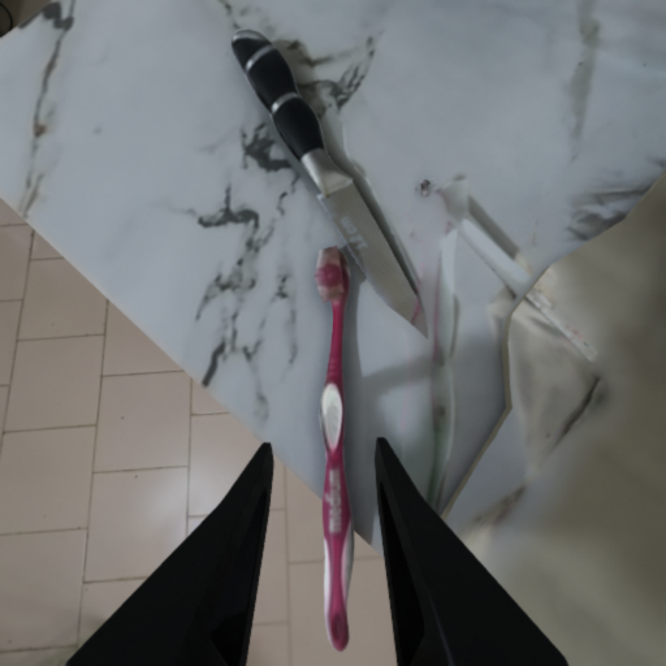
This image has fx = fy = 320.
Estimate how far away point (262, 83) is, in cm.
18.8
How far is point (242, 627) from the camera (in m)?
0.096
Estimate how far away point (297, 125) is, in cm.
18.2
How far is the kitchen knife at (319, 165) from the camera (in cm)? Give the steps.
True span ≈ 19.9 cm
Edge pixels: (243, 28), (404, 318)
Span in pixels = √((404 − 243)² + (318 − 28)²) = 332 px
Distance from the camera = focal length × true span / span in pixels = 320 × 19.9 / 332 = 19.2 cm
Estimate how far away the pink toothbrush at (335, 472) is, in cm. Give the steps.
True span ≈ 18.3 cm
Edge pixels: (331, 247), (339, 651)
Span in pixels = √((339 − 331)² + (651 − 247)²) = 404 px
Distance from the camera = focal length × true span / span in pixels = 320 × 18.3 / 404 = 14.5 cm
